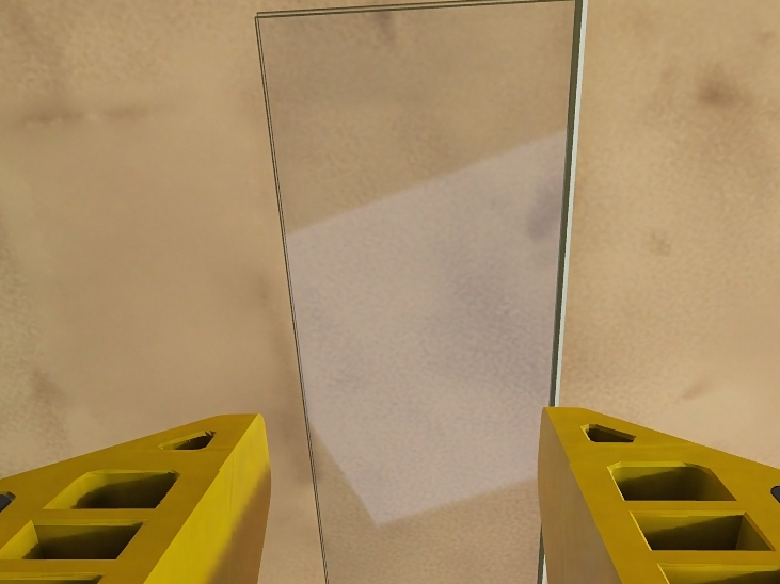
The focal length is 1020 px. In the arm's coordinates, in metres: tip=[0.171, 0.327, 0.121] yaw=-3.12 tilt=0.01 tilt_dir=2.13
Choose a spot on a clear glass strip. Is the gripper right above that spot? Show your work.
Clear glass strip: at (477, 196)
Spot straight below the gripper: (415, 208)
Gap right in the picture ≈ 0.012 m
Gap up in the picture ≈ 0.002 m
Picture right, in the arm's axes = (cos(yaw), sin(yaw)) = (cos(-3.12), sin(-3.12)) = (-1.000, -0.022)
Picture up, in the arm's axes = (-sin(yaw), cos(yaw)) = (0.022, -1.000)
Move = gap right × picture right + gap up × picture up = 0.012 × (-1.000, -0.022) + 0.002 × (0.022, -1.000) = (-0.012, -0.002) m
Target = tip + move = (0.171, 0.327) + (-0.012, -0.002) = (0.159, 0.325) m
Length of the move = √((-0.012)² + (-0.002)²) = 0.012 m
Lined up (within 0.02 m)? 0.012 < 0.02, so yes
